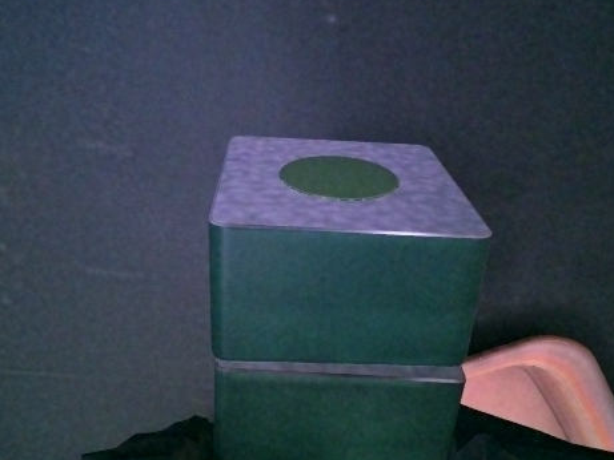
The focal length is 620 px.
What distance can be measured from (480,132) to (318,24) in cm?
5.2

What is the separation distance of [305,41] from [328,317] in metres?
0.094

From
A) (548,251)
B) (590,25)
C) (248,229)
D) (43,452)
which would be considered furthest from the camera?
(43,452)

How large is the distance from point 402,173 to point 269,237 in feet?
0.098

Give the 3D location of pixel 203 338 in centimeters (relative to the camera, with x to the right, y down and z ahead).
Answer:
(-3.3, 3.4, 19.3)

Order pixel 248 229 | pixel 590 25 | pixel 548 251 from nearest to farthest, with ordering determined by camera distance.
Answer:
pixel 248 229, pixel 590 25, pixel 548 251

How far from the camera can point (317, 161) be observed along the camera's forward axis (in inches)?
3.96

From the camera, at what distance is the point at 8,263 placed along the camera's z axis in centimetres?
18.2

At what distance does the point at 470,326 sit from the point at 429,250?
14mm

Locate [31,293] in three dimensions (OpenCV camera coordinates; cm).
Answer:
(-8.4, 1.9, 18.6)

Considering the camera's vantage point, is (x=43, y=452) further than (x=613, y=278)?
Yes

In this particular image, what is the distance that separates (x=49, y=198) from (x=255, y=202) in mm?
110

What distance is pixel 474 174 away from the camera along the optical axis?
6.76 inches

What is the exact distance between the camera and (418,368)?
0.092 metres

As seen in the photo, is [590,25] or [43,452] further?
[43,452]

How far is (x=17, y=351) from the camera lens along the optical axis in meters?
0.195

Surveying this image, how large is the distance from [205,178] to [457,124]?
0.229 ft

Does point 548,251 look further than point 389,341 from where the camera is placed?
Yes

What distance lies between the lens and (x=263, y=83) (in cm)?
16.1

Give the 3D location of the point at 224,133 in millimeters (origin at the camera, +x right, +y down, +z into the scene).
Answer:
(-22, -26, 166)

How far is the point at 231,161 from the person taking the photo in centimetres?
9.9

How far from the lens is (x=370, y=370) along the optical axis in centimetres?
9.0

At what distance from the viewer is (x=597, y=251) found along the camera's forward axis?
182mm
